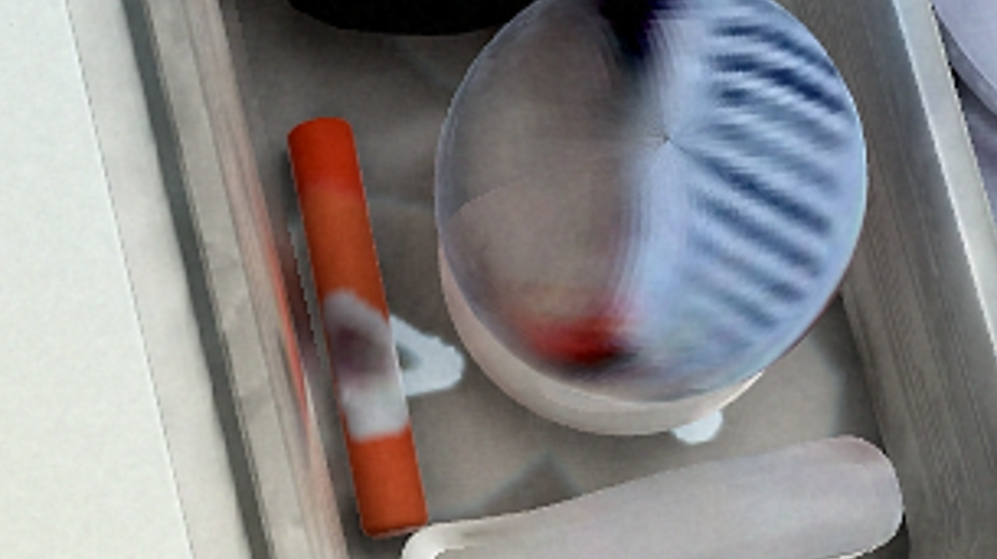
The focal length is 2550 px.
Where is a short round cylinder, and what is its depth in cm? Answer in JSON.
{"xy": [609, 129], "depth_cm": 38.6}
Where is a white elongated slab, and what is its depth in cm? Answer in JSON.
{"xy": [684, 524], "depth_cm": 39.8}
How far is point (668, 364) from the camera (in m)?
0.394
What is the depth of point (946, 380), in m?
0.421
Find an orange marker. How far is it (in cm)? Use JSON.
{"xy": [312, 155], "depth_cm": 45.0}
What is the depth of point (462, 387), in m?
0.458
